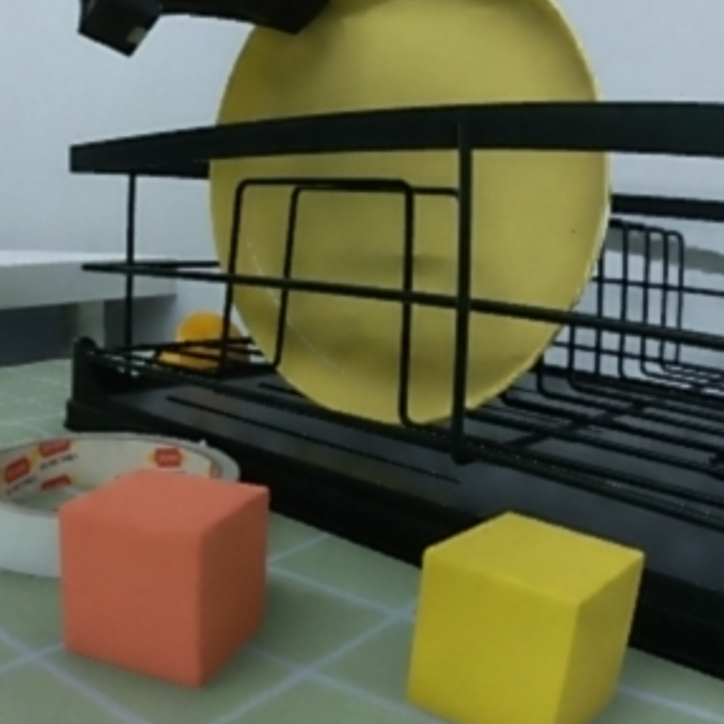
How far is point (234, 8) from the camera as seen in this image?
0.310 m

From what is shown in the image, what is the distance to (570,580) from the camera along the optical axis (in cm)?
14.9

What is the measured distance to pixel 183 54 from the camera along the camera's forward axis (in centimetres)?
70.1

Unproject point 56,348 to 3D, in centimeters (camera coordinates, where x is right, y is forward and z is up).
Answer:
(-32.2, 85.2, 1.7)

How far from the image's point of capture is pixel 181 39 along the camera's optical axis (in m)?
0.701

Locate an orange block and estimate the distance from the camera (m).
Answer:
(163, 608), 0.163 m

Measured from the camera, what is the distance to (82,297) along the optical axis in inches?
25.65

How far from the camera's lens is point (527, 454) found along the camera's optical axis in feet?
0.764

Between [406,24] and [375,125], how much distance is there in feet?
0.307

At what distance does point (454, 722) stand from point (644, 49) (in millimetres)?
452

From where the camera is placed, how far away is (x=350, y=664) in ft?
0.596

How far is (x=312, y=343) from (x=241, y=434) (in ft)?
0.166

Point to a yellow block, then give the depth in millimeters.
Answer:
[530, 631], 146 millimeters

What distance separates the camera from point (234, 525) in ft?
0.569

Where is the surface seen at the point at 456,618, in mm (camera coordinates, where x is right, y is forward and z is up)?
(19, 157, -49)
